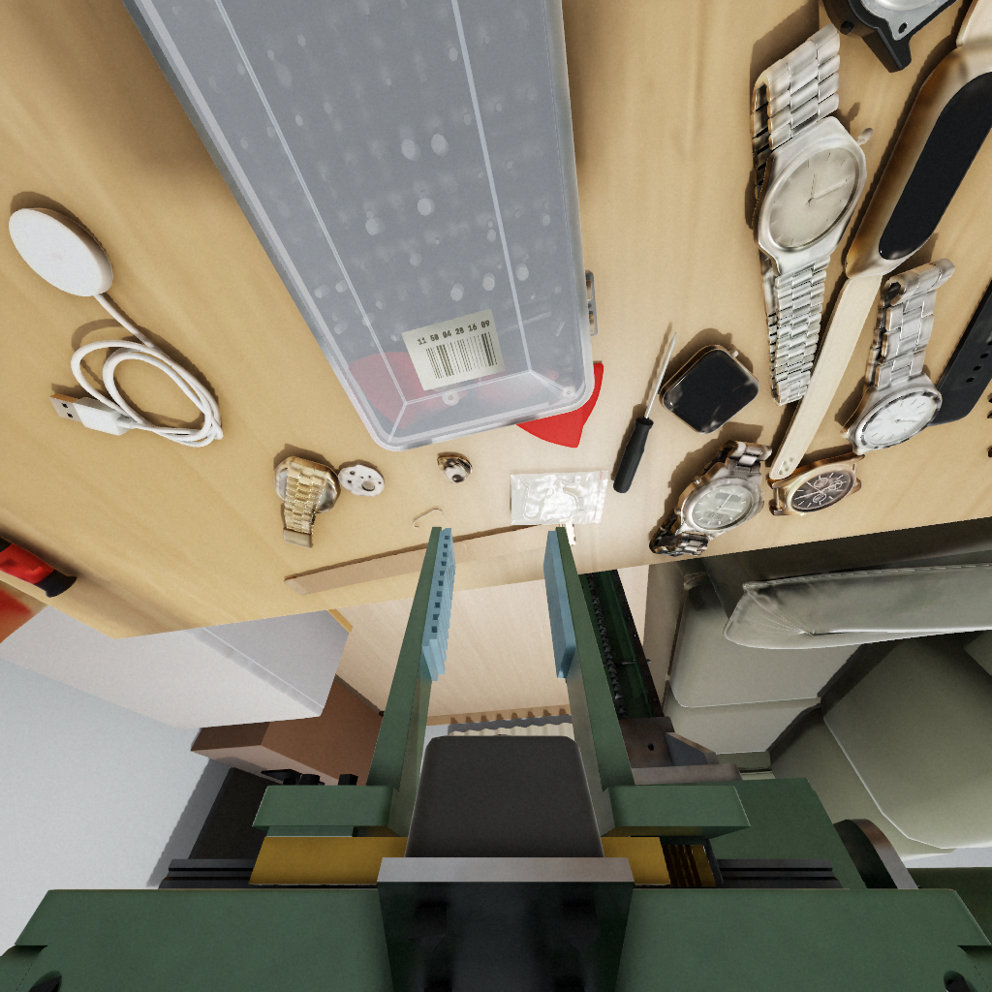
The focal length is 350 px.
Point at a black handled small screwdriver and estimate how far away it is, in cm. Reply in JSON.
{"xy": [628, 461], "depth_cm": 20.0}
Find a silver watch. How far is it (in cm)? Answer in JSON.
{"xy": [801, 210], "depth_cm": 12.5}
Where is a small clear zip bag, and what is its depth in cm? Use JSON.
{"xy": [565, 497], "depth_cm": 22.2}
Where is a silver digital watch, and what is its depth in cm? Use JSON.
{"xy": [712, 509], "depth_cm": 20.9}
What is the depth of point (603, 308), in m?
0.158
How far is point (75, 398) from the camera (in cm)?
18.2
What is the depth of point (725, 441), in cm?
20.3
